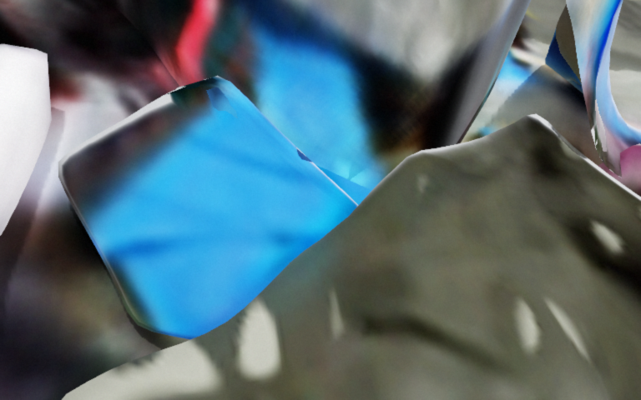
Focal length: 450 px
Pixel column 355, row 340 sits 0.112 m from the camera.
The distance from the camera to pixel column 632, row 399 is 0.118 m.
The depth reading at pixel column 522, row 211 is 0.141 m.
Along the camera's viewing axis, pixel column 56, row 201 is 0.140 m out.
